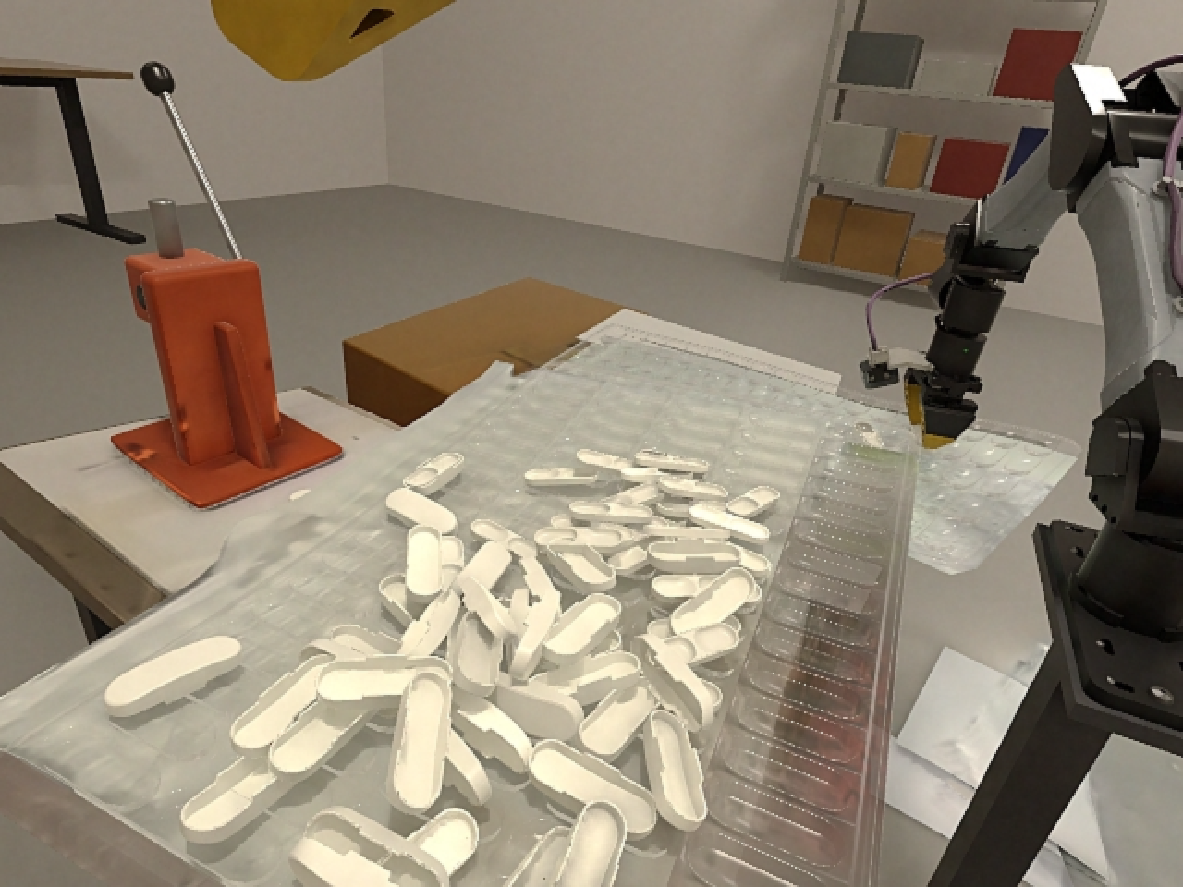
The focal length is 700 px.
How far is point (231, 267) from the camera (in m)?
0.667
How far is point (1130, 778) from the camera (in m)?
1.094
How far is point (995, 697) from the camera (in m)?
1.182
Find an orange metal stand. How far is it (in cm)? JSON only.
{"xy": [215, 444], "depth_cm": 71.2}
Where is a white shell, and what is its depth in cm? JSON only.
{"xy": [439, 621], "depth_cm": 40.3}
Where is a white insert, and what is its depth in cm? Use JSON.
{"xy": [601, 544], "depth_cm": 49.3}
